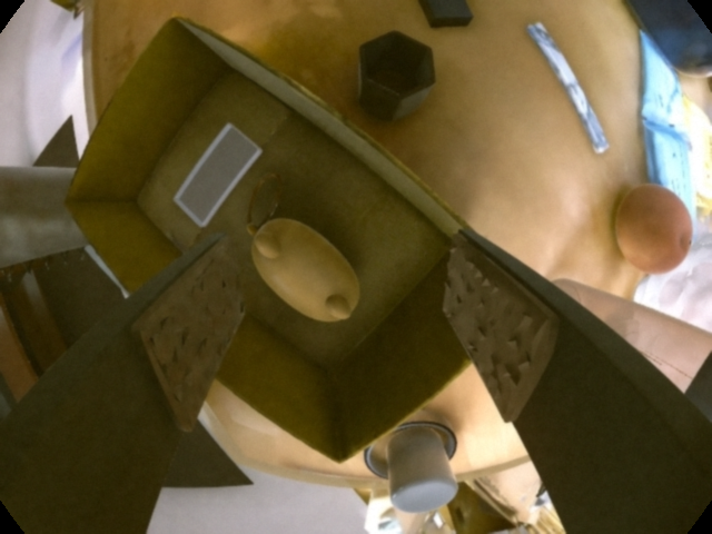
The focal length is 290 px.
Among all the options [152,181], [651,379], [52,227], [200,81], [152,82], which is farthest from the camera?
[52,227]

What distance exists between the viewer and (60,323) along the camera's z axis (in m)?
1.004

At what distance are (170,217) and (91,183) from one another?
0.065 metres

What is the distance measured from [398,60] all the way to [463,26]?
7.3 centimetres

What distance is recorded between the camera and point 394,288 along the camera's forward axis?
0.189 m

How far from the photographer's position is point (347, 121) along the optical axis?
10.4 centimetres

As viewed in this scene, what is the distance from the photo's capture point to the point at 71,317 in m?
0.995

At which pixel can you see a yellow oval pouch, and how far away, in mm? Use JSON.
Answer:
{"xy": [292, 267], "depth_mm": 133}

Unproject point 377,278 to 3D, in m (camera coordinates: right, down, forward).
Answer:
(0.014, 0.007, 0.187)

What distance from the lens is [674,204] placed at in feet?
0.392

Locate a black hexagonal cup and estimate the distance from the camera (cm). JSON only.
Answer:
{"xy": [389, 80], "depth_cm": 15.7}

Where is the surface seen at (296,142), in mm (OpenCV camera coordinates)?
(-37, -78, 170)

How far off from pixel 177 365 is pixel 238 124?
0.171 metres

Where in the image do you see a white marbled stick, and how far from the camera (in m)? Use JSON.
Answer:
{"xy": [574, 95], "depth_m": 0.154}

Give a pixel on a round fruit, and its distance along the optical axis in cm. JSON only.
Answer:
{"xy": [664, 241], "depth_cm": 12.5}

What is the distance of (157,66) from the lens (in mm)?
106

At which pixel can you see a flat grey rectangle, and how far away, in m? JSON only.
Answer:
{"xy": [213, 168], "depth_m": 0.164}

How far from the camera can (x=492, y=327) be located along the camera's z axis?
0.176ft

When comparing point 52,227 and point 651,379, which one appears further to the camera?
point 52,227

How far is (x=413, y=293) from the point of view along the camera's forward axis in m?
0.187

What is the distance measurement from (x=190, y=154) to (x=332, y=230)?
11.3cm

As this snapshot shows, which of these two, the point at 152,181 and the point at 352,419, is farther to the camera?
the point at 152,181

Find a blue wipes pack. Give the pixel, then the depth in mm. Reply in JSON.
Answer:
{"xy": [648, 111], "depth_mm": 149}
